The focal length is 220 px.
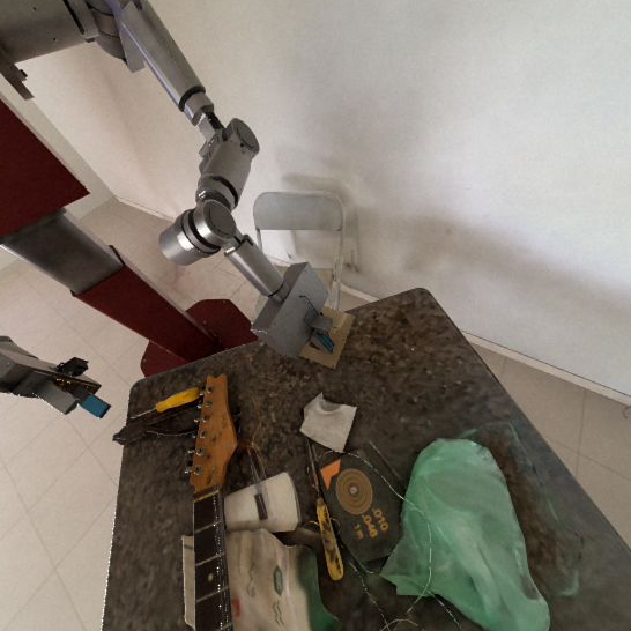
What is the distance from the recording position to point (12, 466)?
1068 millimetres

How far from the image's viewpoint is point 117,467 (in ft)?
3.426

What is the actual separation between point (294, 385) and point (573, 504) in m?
0.459

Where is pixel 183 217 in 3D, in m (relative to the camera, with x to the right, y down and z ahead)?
(-0.163, -0.119, 0.259)

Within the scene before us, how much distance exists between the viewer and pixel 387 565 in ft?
1.013

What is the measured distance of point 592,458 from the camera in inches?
38.74

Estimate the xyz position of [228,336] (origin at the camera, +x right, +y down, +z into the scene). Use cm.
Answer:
(-42.7, 10.1, 102.8)

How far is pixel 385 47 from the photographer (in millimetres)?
583

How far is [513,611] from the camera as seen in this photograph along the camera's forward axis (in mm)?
260

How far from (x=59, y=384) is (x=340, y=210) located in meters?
0.904

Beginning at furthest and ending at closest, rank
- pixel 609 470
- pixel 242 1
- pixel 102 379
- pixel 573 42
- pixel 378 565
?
pixel 102 379 → pixel 609 470 → pixel 242 1 → pixel 573 42 → pixel 378 565

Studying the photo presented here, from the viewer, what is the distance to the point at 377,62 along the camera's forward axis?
2.001 ft

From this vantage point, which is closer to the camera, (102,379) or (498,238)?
(498,238)

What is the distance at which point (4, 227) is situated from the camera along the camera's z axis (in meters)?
0.359

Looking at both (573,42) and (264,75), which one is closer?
(573,42)

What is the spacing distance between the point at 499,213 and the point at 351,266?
2.195ft

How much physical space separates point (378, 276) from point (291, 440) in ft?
3.381
